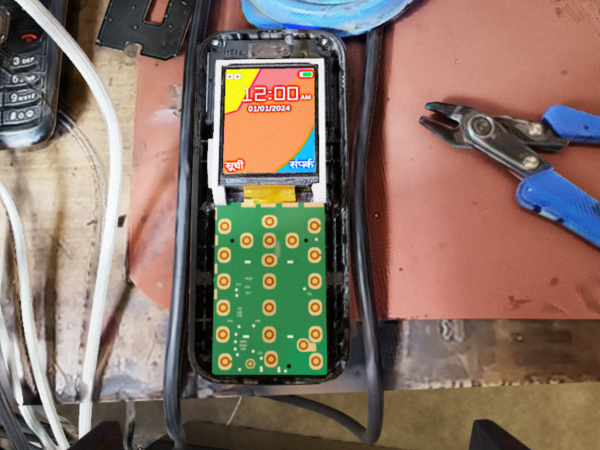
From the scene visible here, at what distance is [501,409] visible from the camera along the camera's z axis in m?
0.972

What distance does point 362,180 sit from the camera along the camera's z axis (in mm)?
191

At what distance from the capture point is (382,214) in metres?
0.195

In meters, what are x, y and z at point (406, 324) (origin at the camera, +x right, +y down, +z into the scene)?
(0.035, 0.033, 0.191)

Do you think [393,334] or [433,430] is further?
[433,430]

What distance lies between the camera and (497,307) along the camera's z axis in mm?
188

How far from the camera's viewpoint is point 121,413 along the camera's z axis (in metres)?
0.969

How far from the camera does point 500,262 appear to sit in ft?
0.627

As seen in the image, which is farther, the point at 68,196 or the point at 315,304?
the point at 68,196

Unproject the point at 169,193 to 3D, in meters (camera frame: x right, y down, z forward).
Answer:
(-0.044, -0.010, 0.196)

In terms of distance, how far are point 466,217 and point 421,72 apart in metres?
0.053

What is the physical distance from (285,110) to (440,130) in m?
0.052

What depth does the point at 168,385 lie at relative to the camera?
7.17 inches

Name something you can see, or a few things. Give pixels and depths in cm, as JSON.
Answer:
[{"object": "black phone", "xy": [300, 276], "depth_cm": 17.7}, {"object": "black cable", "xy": [370, 297], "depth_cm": 18.3}]

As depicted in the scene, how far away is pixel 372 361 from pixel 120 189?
0.092 metres

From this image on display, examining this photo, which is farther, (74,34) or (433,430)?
(433,430)

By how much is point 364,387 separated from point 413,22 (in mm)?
127

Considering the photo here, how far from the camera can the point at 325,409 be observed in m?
0.275
